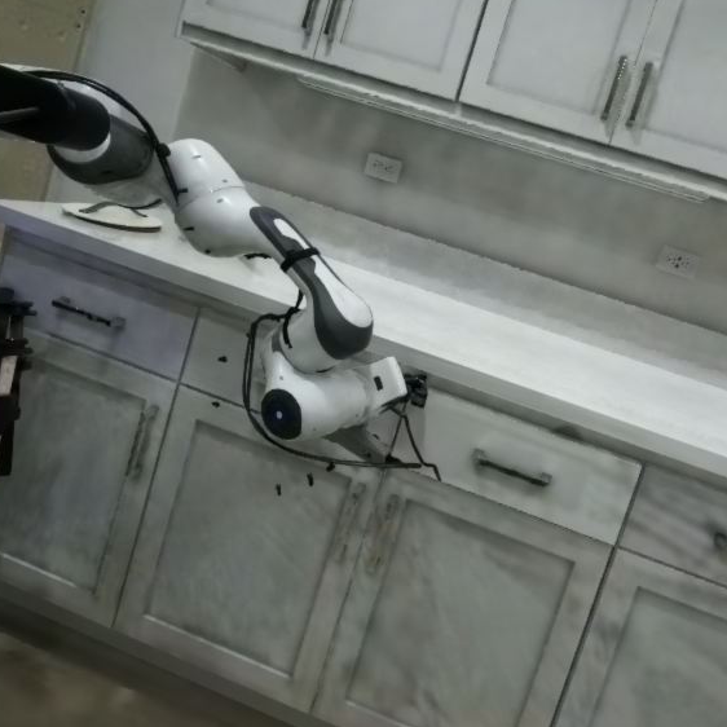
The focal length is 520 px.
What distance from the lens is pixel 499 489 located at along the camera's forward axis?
1.030 metres

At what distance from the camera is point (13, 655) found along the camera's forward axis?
4.973ft

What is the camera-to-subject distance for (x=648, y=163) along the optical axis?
1.061 meters

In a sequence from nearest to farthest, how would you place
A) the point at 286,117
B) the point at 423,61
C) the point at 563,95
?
the point at 563,95
the point at 423,61
the point at 286,117

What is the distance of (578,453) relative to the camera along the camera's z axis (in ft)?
3.150

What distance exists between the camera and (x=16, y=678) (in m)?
1.469

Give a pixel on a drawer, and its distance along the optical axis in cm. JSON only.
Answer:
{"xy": [471, 443], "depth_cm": 102.7}

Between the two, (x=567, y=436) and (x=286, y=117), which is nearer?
(x=567, y=436)

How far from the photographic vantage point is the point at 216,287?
1123 millimetres

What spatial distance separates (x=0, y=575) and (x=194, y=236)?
1050 millimetres

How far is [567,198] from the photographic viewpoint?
1.413 meters

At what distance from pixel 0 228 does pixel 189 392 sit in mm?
1358

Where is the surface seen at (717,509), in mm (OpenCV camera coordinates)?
(653, 262, 905)

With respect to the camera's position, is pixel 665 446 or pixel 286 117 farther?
pixel 286 117

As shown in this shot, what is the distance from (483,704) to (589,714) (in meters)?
0.206

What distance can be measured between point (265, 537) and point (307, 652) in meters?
0.247

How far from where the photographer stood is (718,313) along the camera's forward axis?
134.6cm

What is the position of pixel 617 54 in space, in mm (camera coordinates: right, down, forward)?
(593, -720, 1004)
